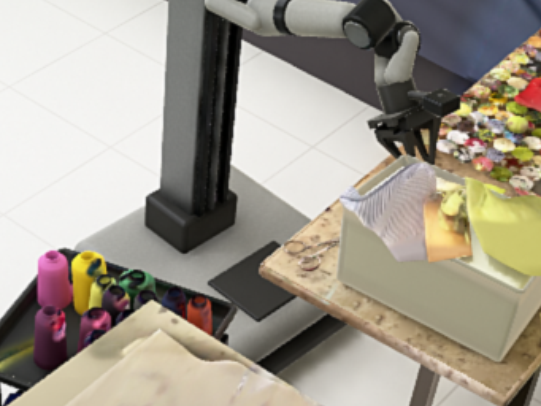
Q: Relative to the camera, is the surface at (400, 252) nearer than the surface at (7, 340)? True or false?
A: true
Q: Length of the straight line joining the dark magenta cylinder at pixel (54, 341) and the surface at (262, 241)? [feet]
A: 3.2 feet
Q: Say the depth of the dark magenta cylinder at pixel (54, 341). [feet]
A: 6.4 feet
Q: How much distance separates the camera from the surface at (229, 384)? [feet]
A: 5.5 feet
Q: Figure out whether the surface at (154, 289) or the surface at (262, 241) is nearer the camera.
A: the surface at (154, 289)
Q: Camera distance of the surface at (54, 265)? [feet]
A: 6.7 feet
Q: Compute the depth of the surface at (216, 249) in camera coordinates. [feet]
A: 9.3 feet
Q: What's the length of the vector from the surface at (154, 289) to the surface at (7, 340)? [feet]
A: 0.8 feet
